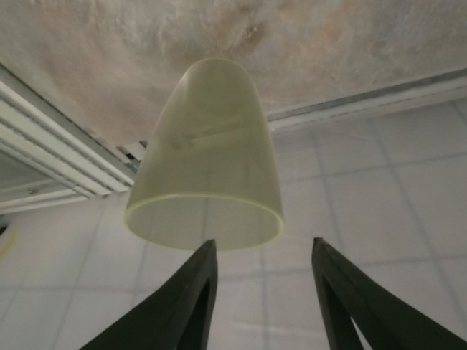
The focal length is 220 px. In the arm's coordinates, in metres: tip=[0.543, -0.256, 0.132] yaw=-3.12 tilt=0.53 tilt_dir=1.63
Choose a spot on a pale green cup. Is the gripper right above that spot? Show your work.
Pale green cup: at (227, 144)
Where the gripper would land: (252, 88)
Offset right in the picture ≈ -0.012 m
Offset up in the picture ≈ 0.030 m, ignoring height (the point only appears below the landing spot because of the viewpoint)
Picture right, in the arm's axes = (cos(yaw), sin(yaw)) = (cos(-3.12), sin(-3.12)) = (-1.000, -0.022)
Picture up, in the arm's axes = (-sin(yaw), cos(yaw)) = (0.022, -1.000)
Move = offset right · picture right + offset up · picture up = -0.012 · (-1.000, -0.022) + 0.030 · (0.022, -1.000) = (0.013, -0.030) m
Target = tip + move = (0.543, -0.256) + (0.013, -0.030) = (0.556, -0.286) m
Length of the move = √(0.013² + (-0.030)²) = 0.033 m
Lined up (within 0.02 m)? 0.033 ≥ 0.02, so no
